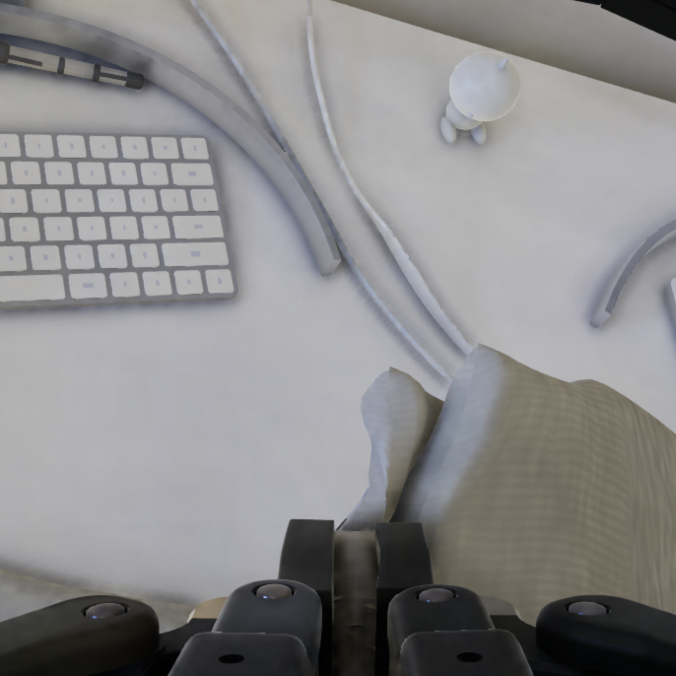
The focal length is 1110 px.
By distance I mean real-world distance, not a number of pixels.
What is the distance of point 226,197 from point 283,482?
0.19 metres

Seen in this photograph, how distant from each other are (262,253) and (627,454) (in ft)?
1.56

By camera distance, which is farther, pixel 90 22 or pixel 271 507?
pixel 90 22

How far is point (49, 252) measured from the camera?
25.02 inches

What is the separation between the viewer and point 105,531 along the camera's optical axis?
58.6cm

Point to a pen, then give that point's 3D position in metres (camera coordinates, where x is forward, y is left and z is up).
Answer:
[54,64], at (0.692, 0.175, 0.169)

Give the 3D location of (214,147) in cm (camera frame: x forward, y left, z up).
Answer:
(71.6, 7.9, 12.3)

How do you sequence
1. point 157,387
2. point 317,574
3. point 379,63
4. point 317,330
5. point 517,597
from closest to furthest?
point 317,574
point 517,597
point 157,387
point 317,330
point 379,63

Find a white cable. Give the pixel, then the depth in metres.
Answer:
[457,337], 0.706 metres

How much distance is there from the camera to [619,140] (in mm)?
849

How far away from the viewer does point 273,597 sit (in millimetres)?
135

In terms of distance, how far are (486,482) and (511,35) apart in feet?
2.43

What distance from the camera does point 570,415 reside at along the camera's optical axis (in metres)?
0.22

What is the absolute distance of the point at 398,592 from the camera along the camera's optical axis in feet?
0.47

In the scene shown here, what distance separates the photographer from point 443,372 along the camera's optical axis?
2.262ft

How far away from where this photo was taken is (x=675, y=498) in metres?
0.26

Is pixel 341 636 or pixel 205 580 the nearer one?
pixel 341 636

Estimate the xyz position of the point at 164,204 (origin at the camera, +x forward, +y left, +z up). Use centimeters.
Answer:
(67.3, 10.5, 8.1)

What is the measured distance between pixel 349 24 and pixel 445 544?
2.194ft
